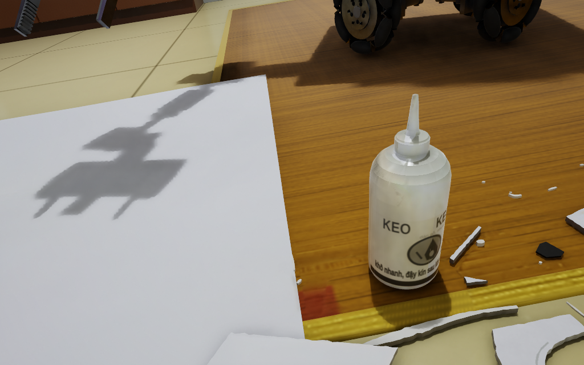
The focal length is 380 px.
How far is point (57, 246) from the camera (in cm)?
37.6
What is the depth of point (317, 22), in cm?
126.0
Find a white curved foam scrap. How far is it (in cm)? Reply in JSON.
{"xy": [534, 337], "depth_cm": 23.1}
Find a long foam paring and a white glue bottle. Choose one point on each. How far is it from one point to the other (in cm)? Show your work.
Long foam paring: pixel (425, 328), depth ≈ 24.7 cm
White glue bottle: pixel (417, 206), depth ≈ 23.7 cm
Offset in the image plane ≈ 8.1 cm
Depth offset = 24.7 − 23.7 = 1.0 cm
Distance = √(offset in the image plane² + depth offset²) = √(8.1² + 1.0²) = 8.2 cm
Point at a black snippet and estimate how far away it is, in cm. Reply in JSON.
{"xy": [551, 249], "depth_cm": 28.9}
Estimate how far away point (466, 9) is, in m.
0.774
